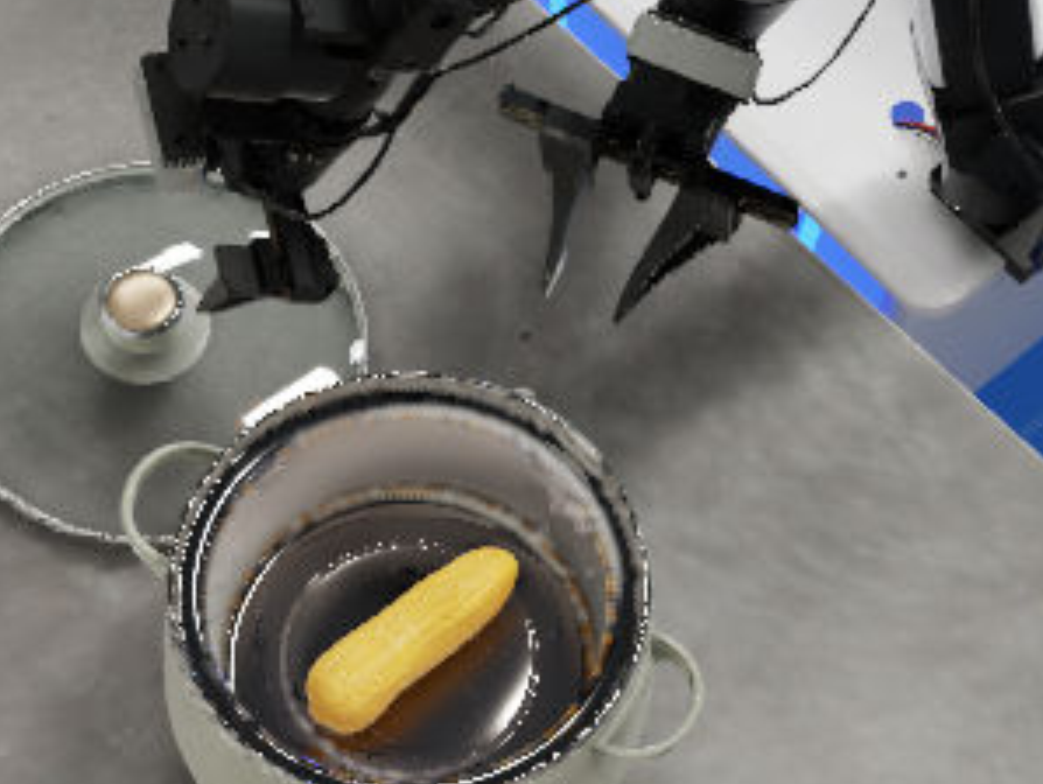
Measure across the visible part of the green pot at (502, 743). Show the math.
Real span ~ 25.0 cm
Opposite edges: (172, 724), (647, 543)
Apparent span = sqrt((647 - 172)**2 + (724 - 543)**2) = 508 px
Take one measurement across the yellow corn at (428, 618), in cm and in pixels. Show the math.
Real span ~ 13.3 cm
Opposite edges: (313, 717), (507, 551)
Apparent span = sqrt((507 - 313)**2 + (717 - 551)**2) = 255 px
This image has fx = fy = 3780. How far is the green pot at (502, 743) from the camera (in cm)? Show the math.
Distance from the camera = focal length * real span / apparent span = 3780 * 25.0 / 508 = 186.0 cm
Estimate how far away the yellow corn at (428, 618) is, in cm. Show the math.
Distance from the camera = focal length * real span / apparent span = 3780 * 13.3 / 255 = 197.2 cm
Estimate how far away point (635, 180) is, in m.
1.964
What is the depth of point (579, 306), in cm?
207.0
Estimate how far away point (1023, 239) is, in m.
2.072
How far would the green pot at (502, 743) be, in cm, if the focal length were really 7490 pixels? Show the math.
Distance from the camera = focal length * real span / apparent span = 7490 * 25.0 / 508 = 368.6 cm
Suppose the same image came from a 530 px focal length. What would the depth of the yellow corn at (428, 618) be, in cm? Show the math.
Distance from the camera = focal length * real span / apparent span = 530 * 13.3 / 255 = 27.6 cm
